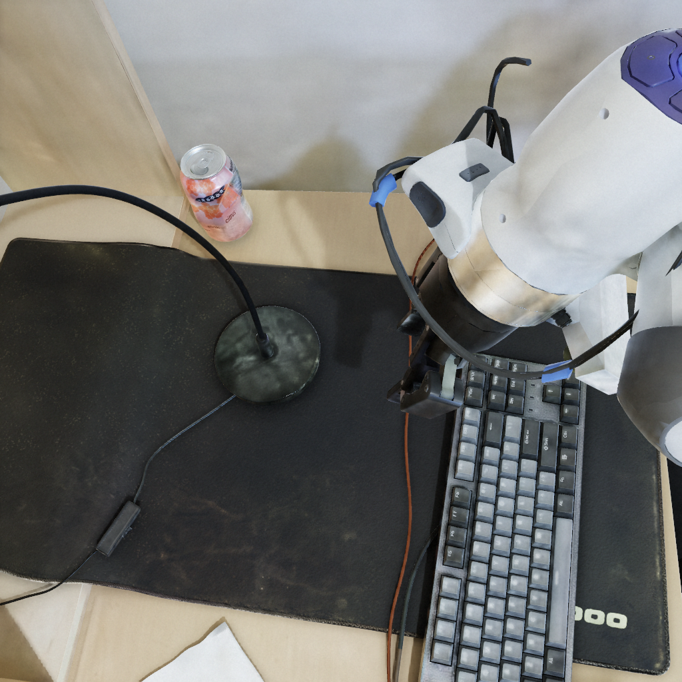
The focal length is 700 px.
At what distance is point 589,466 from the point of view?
72.5 centimetres

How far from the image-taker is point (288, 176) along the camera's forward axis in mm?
1412

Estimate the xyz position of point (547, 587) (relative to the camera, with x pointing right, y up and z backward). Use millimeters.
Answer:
(193, -230, -653)

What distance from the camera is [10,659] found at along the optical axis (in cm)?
67.2

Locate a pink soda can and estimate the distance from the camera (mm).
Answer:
[215,198], 814 mm

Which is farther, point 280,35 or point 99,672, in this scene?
point 280,35

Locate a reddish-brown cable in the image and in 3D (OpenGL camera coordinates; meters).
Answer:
(389, 671), at (0.045, -0.309, -0.653)

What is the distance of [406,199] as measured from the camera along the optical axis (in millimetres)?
907

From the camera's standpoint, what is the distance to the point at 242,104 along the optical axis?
125.1 centimetres

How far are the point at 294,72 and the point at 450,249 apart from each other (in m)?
0.854

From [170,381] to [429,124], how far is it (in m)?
0.718

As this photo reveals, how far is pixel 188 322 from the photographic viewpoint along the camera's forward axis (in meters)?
0.843

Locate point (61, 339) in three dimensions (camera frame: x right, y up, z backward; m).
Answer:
(-0.330, 0.002, -0.826)

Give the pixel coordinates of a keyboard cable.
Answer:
(432, 535)

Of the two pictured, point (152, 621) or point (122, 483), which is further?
point (122, 483)

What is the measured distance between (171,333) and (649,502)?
0.555m

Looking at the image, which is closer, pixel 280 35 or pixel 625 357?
pixel 625 357

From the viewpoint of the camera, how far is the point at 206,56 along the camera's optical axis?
1.162 meters

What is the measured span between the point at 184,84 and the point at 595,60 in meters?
0.685

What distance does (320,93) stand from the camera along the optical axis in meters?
1.212

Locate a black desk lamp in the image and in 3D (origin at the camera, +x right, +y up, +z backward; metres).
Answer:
[252,358], at (-0.100, -0.020, -0.794)
